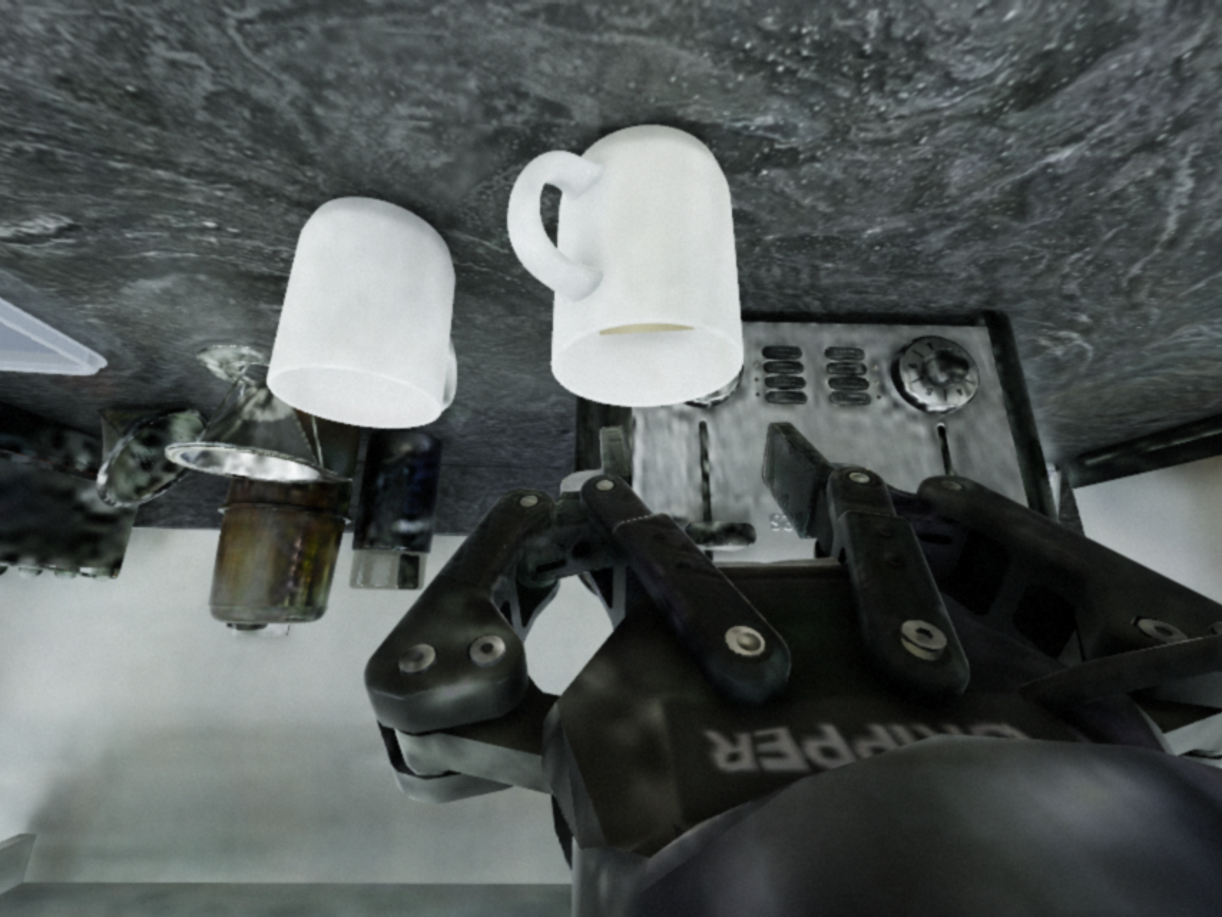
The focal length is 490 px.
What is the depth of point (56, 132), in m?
0.204
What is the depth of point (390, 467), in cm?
53.8
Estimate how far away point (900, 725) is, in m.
0.065
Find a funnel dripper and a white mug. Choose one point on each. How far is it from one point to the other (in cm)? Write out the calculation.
Funnel dripper: at (255, 420), depth ~ 38.0 cm
White mug: at (394, 350), depth ~ 21.5 cm
Gap across the image ~ 17.3 cm
Depth gap = 38.0 - 21.5 = 16.5 cm
Distance = sqrt(gap across the image**2 + depth gap**2) = sqrt(17.3**2 + 16.5**2) = 23.9 cm
